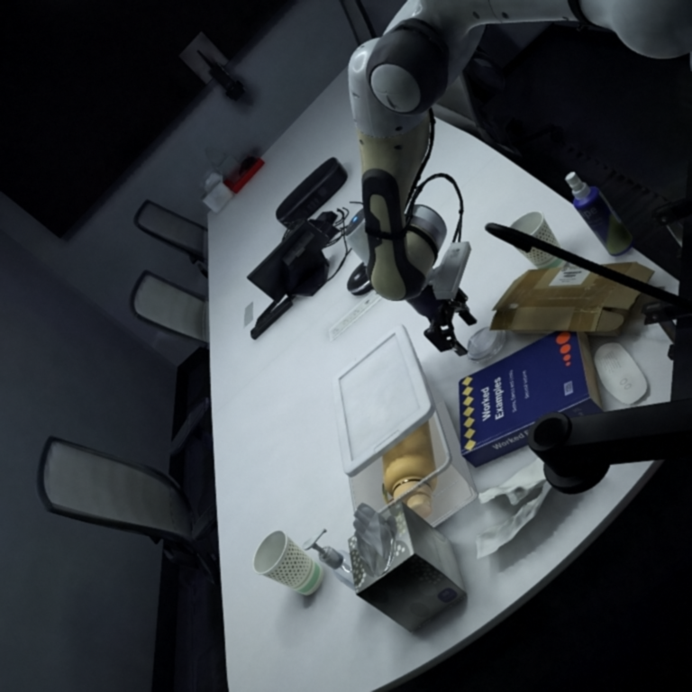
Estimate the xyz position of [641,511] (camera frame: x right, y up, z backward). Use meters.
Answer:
(0.745, -0.417, -1.816)

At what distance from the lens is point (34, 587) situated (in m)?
2.529

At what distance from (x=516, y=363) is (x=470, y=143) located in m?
1.086

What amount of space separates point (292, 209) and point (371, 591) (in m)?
1.918

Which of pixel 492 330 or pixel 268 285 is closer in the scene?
pixel 492 330

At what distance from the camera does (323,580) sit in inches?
52.59

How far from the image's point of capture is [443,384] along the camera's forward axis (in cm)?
146.8

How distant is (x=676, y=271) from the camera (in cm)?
227.2

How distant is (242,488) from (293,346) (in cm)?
49.6

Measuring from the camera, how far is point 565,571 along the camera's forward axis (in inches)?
73.07

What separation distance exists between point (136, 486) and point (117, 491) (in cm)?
9.4

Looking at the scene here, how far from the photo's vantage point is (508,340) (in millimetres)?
1412

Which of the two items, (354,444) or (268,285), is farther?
(268,285)

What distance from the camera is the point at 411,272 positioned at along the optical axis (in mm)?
1175

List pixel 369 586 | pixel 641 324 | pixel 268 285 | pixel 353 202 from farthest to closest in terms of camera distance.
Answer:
pixel 353 202
pixel 268 285
pixel 641 324
pixel 369 586

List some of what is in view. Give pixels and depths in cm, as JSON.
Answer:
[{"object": "purple spray bottle", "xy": [622, 241], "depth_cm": 131.8}, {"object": "speakerphone", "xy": [309, 197], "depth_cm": 272.4}, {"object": "crumpled napkins", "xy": [525, 477], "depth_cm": 114.2}, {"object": "tissue box", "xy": [416, 571], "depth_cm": 104.6}, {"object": "chair", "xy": [189, 326], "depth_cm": 285.5}]

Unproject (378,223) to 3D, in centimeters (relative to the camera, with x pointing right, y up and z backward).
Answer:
(5.1, 19.1, -111.8)

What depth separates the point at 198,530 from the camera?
201.2 centimetres
